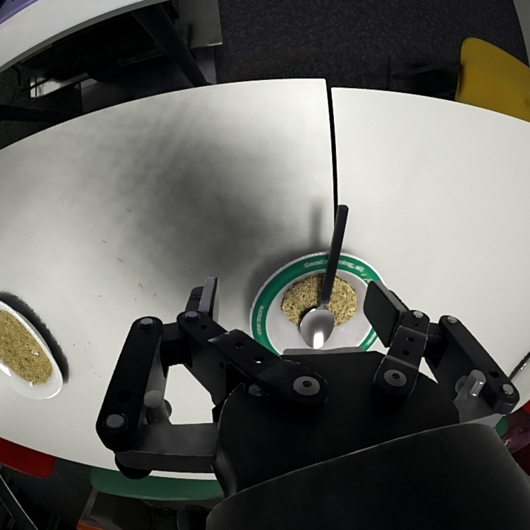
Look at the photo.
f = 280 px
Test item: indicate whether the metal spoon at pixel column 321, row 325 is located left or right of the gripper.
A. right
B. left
A. right
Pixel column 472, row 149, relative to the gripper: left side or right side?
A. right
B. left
A. right
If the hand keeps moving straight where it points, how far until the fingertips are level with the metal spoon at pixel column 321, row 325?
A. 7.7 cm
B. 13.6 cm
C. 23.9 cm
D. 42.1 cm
B. 13.6 cm
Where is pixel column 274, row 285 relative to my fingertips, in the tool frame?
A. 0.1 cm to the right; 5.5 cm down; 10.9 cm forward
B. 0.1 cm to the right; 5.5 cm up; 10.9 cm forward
A. 0.1 cm to the right; 5.5 cm down; 10.9 cm forward
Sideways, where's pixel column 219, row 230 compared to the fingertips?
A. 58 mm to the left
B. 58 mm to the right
A. 58 mm to the left
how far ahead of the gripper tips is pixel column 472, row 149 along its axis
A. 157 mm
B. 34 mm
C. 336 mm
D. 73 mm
A. 157 mm
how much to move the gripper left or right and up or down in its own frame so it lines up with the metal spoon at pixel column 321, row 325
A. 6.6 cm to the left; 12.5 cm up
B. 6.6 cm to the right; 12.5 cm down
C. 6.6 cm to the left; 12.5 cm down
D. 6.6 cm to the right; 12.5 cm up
B. 6.6 cm to the right; 12.5 cm down
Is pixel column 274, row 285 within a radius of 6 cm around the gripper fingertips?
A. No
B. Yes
A. No
